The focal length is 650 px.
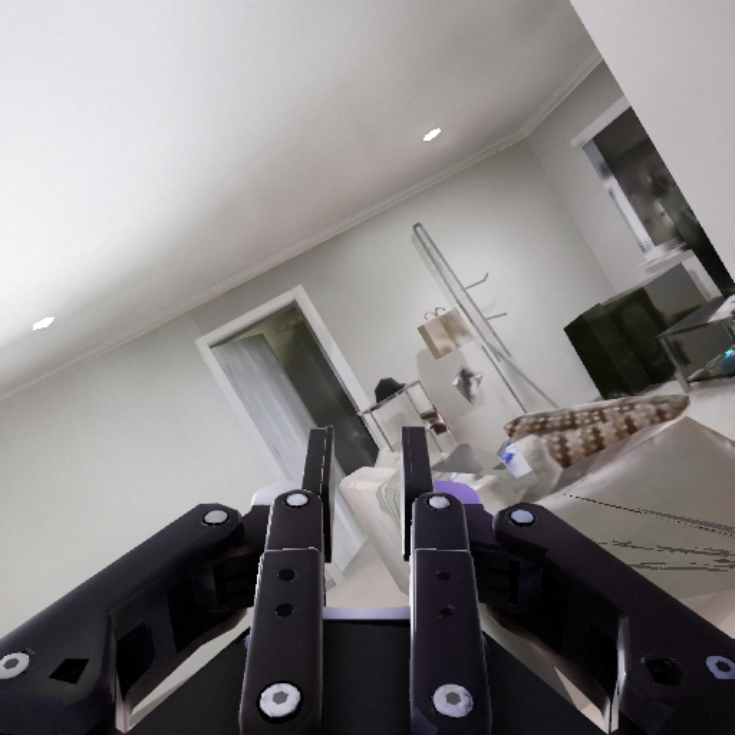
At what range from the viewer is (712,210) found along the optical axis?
3.217 feet

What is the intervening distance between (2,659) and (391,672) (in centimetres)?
6.4

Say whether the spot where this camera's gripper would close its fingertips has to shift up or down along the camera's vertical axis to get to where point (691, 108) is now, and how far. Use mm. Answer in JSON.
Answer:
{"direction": "up", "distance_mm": 394}

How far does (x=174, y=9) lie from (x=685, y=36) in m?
1.423

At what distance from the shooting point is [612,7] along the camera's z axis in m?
0.953

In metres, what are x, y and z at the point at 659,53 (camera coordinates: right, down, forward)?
(0.414, -0.445, 0.925)

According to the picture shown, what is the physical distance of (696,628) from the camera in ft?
0.374

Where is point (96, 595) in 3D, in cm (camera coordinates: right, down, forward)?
(-5.0, 4.2, 12.1)

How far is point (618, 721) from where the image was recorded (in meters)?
0.107

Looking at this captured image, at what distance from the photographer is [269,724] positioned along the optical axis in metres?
0.092

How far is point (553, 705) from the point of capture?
0.105 m

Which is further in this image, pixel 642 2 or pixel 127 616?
pixel 642 2

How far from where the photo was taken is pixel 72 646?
4.33 inches

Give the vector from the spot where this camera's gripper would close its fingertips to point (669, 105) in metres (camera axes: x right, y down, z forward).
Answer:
(0.441, -0.409, 0.757)

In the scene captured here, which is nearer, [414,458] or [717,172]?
[414,458]

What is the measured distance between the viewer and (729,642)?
0.111 m

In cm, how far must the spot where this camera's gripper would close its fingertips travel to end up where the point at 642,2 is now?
96.9

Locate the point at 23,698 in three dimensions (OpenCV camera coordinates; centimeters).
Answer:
(-5.3, 5.1, 10.1)

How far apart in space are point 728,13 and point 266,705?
0.990 metres

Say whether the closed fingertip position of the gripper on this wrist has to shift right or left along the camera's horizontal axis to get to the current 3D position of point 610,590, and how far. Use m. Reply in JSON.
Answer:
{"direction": "right", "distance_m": 0.046}

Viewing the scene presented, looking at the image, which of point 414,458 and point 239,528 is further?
point 414,458

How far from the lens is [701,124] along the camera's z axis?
92.5 cm

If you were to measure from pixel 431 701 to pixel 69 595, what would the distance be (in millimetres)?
70

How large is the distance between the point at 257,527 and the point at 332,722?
0.186 ft

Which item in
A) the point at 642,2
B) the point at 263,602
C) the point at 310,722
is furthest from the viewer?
the point at 642,2

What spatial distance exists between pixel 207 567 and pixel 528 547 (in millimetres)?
69

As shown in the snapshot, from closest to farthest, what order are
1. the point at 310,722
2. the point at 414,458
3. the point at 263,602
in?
1. the point at 310,722
2. the point at 263,602
3. the point at 414,458
